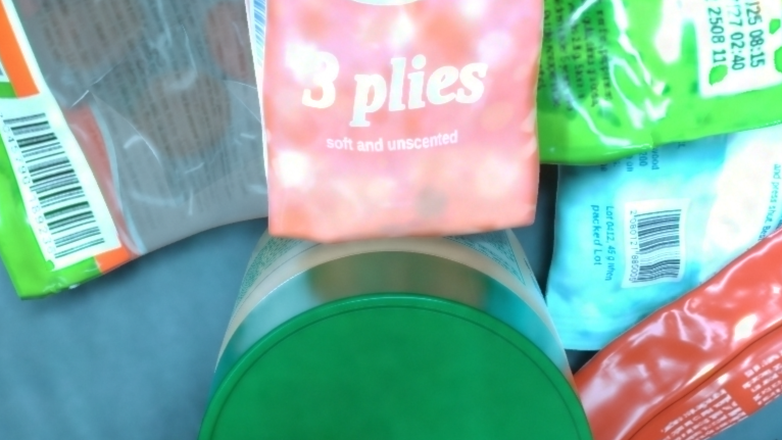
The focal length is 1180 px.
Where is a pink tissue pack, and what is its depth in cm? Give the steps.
Position in the image: (446, 50)
Endpoints: (251, 42), (544, 10)
Apparent size = sqrt((544 - 251)^2 + (42 - 10)^2) = 295 px
Actual size: about 5.3 cm
Depth = focal length * actual size / apparent size = 1180 * 5.3 / 295 = 21.2 cm
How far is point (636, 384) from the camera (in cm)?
24.5
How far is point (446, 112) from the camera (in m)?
0.199
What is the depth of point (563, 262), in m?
0.249
